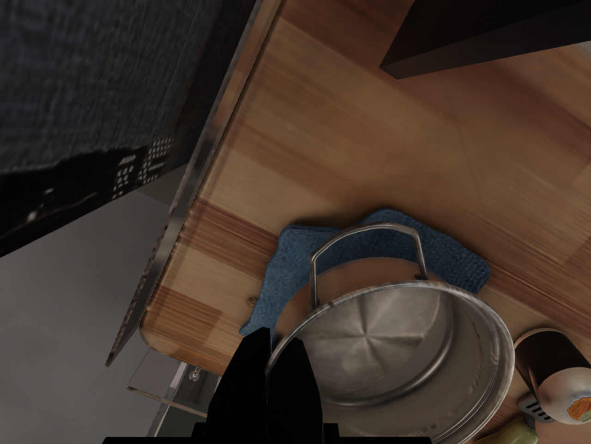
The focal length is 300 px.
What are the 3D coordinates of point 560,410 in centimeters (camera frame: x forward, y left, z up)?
(14.9, -13.3, -9.4)

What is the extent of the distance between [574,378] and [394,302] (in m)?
0.105

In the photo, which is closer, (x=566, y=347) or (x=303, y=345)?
(x=303, y=345)

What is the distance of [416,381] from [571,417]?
0.264 feet

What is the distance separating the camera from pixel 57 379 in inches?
35.46

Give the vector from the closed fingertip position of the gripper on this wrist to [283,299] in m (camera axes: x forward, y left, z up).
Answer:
(0.037, -0.002, 0.014)

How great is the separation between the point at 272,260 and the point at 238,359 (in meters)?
0.059

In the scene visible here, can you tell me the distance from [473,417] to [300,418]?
3.38 inches

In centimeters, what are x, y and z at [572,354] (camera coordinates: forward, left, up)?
(15.8, -14.7, -7.0)

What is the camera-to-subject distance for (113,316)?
0.812 meters

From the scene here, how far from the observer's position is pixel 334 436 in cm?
8.9

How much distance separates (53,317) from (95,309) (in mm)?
129

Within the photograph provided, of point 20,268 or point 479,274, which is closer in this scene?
point 479,274

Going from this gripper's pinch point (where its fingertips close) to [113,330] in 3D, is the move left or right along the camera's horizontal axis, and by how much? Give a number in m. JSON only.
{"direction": "left", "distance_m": 0.499}

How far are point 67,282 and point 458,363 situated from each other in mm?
932

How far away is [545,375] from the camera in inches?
6.13

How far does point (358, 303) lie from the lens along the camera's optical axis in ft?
0.429

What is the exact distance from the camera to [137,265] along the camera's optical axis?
2.472ft

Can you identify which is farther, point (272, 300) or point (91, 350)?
point (91, 350)

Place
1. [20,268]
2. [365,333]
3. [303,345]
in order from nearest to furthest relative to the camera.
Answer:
[303,345], [365,333], [20,268]

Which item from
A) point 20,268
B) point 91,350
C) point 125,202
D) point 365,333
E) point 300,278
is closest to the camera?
point 365,333

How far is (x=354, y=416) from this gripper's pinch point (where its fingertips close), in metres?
0.057

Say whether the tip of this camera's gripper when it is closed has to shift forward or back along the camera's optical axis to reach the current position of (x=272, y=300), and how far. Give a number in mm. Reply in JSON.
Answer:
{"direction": "forward", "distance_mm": 38}

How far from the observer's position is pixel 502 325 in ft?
0.336

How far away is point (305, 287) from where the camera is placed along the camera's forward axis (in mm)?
118

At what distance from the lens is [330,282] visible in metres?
0.110

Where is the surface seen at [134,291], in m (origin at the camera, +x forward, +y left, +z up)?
(0.782, 0.425, -0.182)
